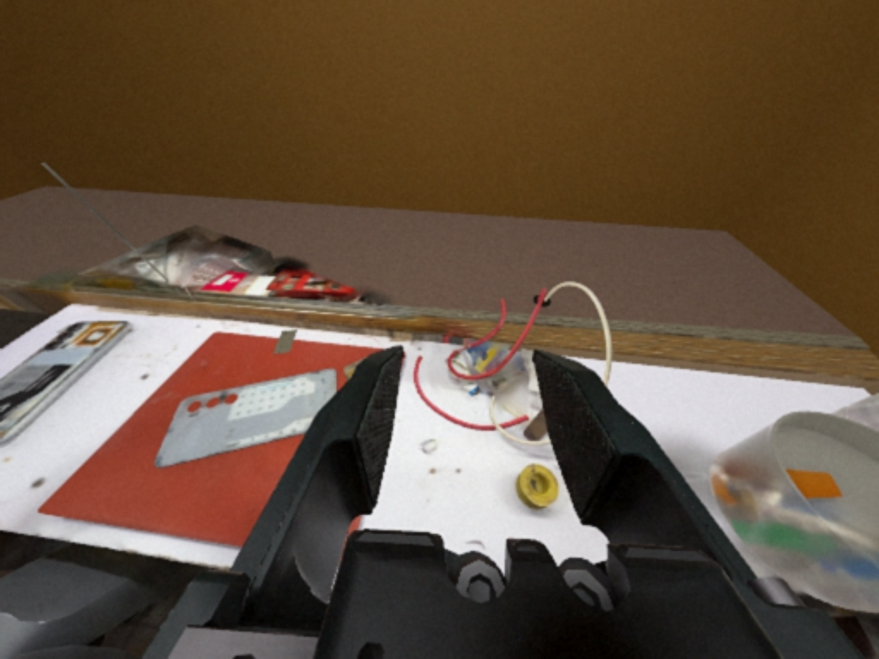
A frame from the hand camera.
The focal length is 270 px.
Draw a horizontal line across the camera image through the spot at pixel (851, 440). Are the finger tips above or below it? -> In the camera image, the finger tips are above the spot at pixel (851, 440).
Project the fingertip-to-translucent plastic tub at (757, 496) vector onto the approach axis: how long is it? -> About 2.9 cm along the axis.
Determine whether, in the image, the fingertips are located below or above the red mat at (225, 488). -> The fingertips appear above the red mat at (225, 488) in the image.
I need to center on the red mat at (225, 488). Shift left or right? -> Confirmed: left.
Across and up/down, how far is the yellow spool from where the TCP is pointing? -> Go 7.6 cm to the right and 17.3 cm down.
